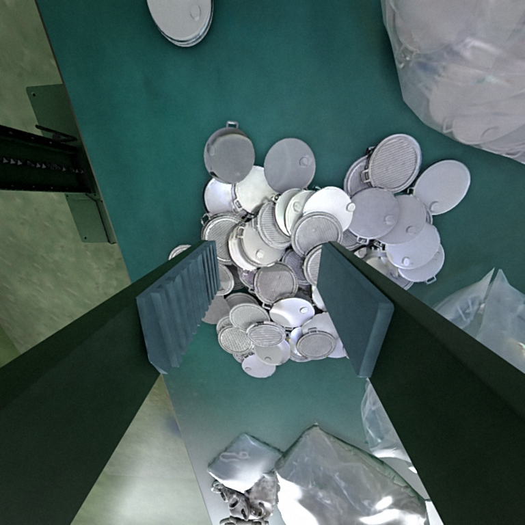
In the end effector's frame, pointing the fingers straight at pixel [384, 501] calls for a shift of 16.6 cm right and 36.7 cm down.
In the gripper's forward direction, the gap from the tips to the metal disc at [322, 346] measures 6.6 cm.
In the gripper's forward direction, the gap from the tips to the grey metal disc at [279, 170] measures 8.6 cm.
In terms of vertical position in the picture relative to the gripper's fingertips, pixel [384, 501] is further down.
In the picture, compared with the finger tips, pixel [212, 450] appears lower.
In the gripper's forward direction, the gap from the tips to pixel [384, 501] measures 2.9 cm.
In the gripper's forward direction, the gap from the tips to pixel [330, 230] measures 6.8 cm.
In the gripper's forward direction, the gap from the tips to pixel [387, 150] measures 8.5 cm.
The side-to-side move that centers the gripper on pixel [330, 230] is 5.0 cm right.
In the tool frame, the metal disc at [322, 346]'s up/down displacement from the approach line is 12.3 cm down.
